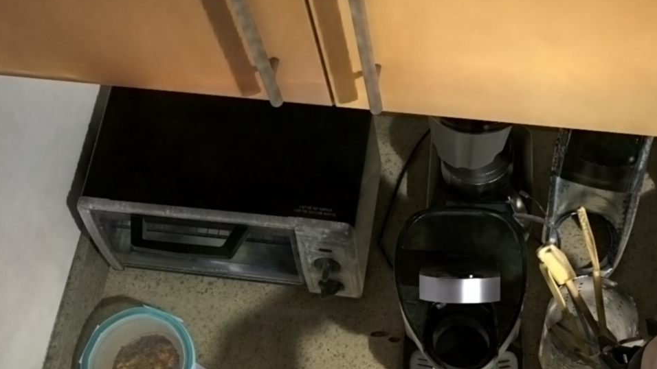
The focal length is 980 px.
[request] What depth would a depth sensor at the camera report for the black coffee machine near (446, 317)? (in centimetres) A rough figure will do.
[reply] 120
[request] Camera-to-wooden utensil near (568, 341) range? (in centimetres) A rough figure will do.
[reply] 131
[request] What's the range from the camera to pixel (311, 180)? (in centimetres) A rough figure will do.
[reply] 135
